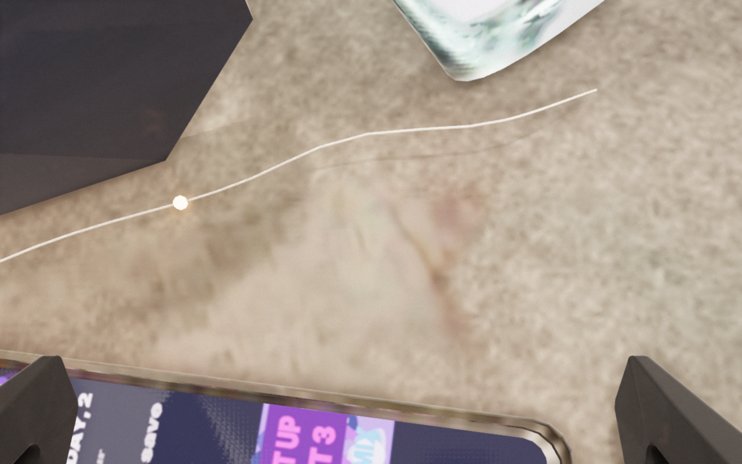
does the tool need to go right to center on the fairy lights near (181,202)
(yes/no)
No.
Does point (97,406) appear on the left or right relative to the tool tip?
left
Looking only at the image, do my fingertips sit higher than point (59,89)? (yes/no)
No.
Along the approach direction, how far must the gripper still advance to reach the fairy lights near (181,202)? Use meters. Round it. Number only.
0.05
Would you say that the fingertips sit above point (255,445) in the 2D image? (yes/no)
Yes.
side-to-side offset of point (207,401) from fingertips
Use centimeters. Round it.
left: 3
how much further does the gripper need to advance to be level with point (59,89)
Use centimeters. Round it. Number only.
5
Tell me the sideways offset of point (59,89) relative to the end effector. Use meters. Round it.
left: 0.06
